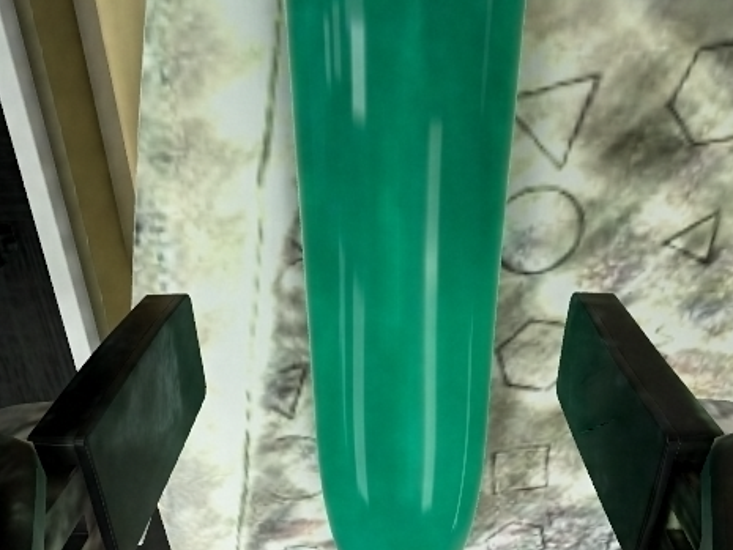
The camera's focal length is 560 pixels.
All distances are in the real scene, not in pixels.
> Determine the distance from the point at x=547, y=87 to the point at x=316, y=175. No need to be exact.
6 cm
> Find the distance between the point at x=316, y=175 and the camera. No need to be exact.
12 cm
> please estimate depth for the point at x=172, y=196
No need to be exact.
14 cm
> Please estimate how far the point at x=172, y=196 lies from the point at x=437, y=3. No need to be exact.
8 cm
> Let me know the depth of the point at x=344, y=492. No need to be exact.
15 cm
> Compared with the point at x=454, y=388, is the point at x=437, y=3 farther from the camera?
no
